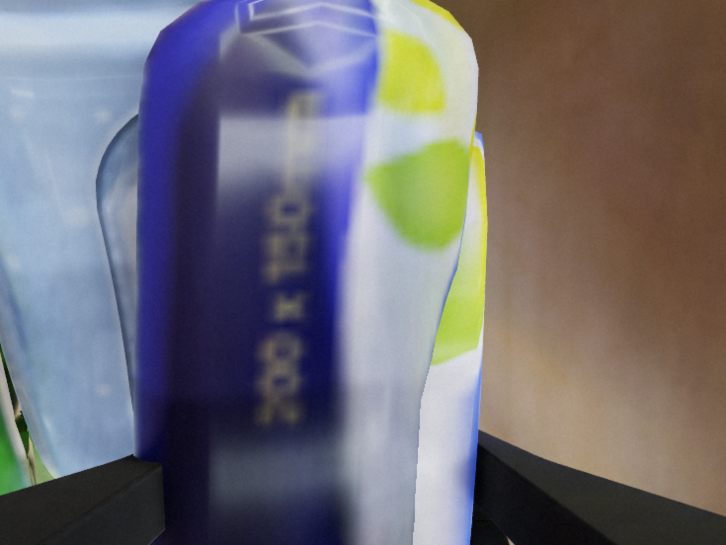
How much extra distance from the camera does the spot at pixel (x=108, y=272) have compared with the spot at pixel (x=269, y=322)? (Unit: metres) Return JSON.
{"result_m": 0.082}
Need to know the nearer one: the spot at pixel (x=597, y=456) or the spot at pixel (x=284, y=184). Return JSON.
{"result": "spot at pixel (x=284, y=184)"}
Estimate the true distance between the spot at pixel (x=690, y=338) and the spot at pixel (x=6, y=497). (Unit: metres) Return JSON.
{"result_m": 0.119}
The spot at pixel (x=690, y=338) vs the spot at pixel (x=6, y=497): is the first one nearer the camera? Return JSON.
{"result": false}
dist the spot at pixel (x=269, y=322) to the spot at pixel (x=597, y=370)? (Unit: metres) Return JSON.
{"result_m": 0.097}
